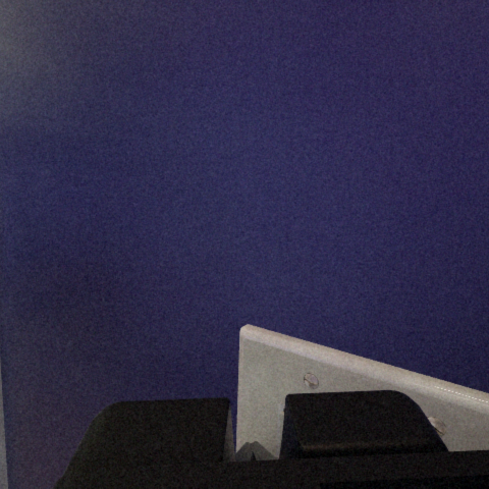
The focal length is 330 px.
The spot at [281, 229] lies ahead of the gripper tips, along the gripper axis, by three centimetres.
Moving straight along its axis, the tool tip reaches the level of the spot at [319, 79] after four centimetres.
The remaining forward travel before the fingers are even with the spot at [200, 338] is five centimetres.
The up/down move of the end effector in its own frame that lines it up with the spot at [281, 229] is nine centimetres up.
For the fingers to line up with the spot at [200, 338], the hand should shift three centimetres to the left.
